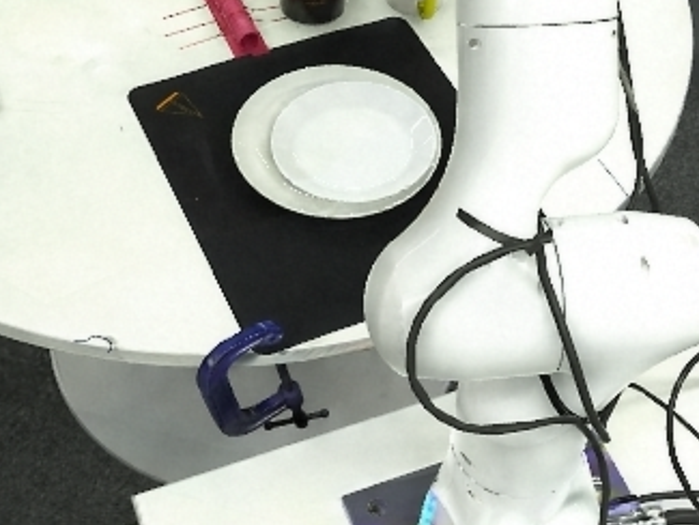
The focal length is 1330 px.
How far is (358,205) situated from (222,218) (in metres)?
0.151

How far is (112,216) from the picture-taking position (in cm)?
149.6

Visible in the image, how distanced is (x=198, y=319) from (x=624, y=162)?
1.755 feet

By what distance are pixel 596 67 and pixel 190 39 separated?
916mm

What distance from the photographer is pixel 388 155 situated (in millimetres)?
1532

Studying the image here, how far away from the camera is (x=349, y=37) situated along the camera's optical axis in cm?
168.9

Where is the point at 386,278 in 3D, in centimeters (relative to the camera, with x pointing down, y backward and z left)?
(1.1, -90.0, -2.5)

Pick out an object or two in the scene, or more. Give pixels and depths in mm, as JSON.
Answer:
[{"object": "small white plate", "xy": [355, 119], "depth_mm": 1570}, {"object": "blue clamp", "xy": [226, 422], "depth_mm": 1452}]

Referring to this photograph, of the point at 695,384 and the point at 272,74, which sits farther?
the point at 272,74

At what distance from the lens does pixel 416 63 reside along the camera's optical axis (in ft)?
5.444

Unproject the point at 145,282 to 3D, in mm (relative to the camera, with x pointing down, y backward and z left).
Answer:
(21, -1437, 216)

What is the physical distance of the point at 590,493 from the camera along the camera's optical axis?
1.108 m

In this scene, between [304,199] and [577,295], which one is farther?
[304,199]

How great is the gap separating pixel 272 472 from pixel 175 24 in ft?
2.230

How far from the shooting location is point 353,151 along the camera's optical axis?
5.039 feet

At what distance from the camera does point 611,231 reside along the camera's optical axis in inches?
35.68

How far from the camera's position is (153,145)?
1.564 m

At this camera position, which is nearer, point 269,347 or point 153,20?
point 269,347
